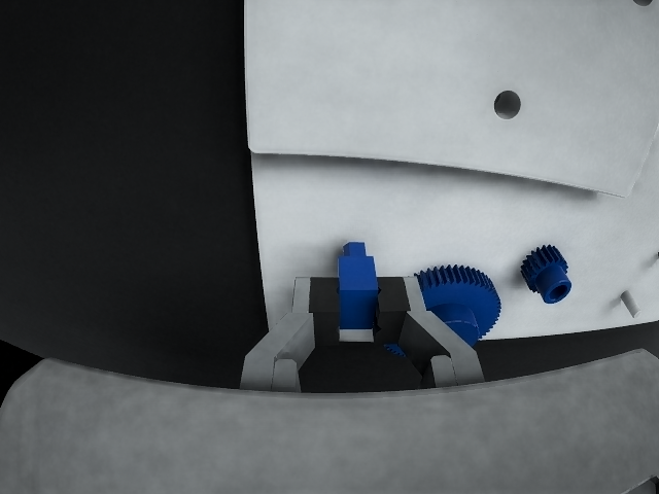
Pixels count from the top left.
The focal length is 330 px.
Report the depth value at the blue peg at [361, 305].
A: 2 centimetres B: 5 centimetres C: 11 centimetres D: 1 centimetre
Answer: C
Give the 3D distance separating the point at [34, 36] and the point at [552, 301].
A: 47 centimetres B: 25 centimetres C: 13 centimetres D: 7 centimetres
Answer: B
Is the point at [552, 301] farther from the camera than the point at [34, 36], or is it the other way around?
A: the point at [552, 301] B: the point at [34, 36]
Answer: A
